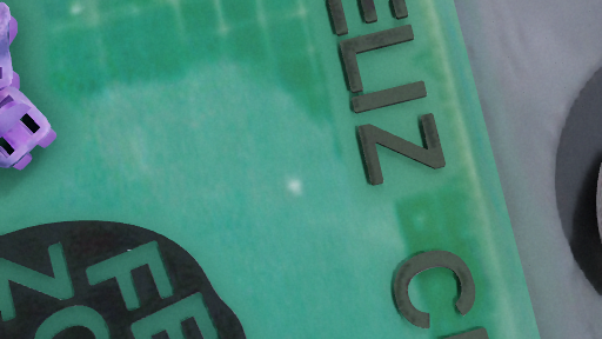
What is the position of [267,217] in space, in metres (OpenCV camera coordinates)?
(-0.010, 0.014, 0.315)

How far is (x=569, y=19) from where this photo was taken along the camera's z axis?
12.65 inches

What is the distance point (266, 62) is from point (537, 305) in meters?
0.11

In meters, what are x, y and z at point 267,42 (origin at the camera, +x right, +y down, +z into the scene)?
(-0.010, -0.039, 0.326)

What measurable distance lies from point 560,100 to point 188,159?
0.11 meters

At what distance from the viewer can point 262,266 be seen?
0.31m

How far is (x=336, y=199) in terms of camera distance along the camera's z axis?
31.5cm

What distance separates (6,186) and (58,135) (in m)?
0.02

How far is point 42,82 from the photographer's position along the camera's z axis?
329 millimetres

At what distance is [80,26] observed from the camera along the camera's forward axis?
0.33 metres

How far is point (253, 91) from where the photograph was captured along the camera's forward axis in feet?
1.06

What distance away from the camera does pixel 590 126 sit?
315 millimetres

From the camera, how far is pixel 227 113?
0.32 m

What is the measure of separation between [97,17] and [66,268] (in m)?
0.08
